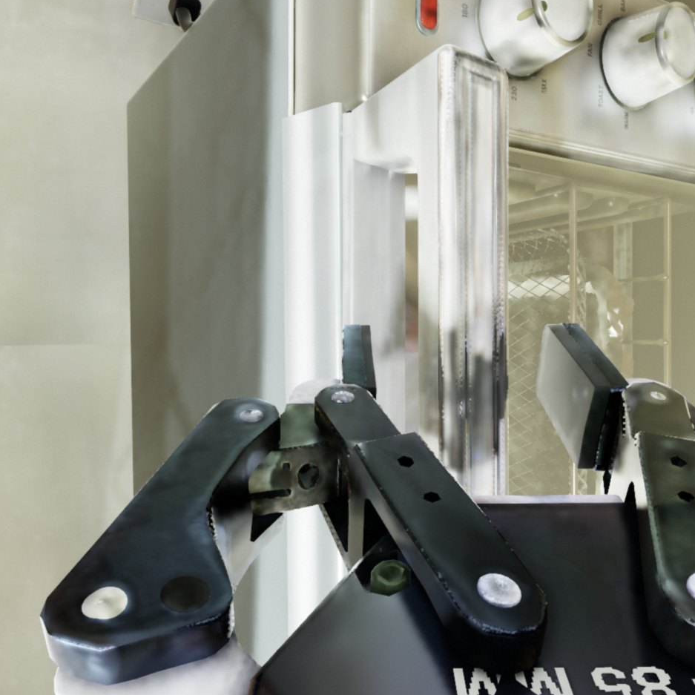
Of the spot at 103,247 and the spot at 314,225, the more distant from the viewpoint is the spot at 103,247.
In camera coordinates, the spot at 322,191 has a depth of 20.7 centimetres.
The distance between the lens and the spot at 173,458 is 10.4 centimetres.
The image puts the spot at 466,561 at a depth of 7.7 centimetres.
